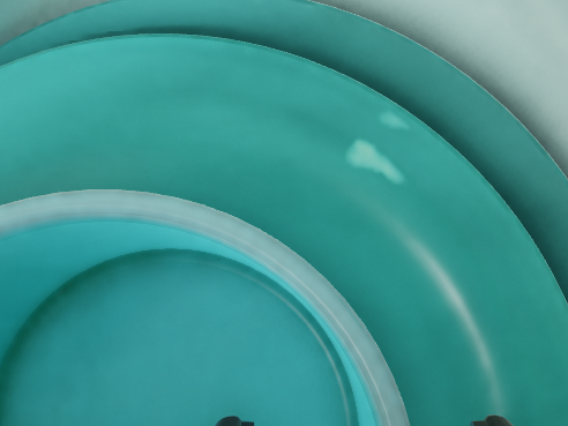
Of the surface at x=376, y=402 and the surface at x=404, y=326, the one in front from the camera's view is the surface at x=376, y=402.
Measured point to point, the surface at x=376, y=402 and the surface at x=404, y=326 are 3.9 centimetres apart.
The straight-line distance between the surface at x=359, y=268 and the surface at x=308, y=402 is 1.6 centimetres.
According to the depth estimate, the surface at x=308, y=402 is 12.6 centimetres from the camera.
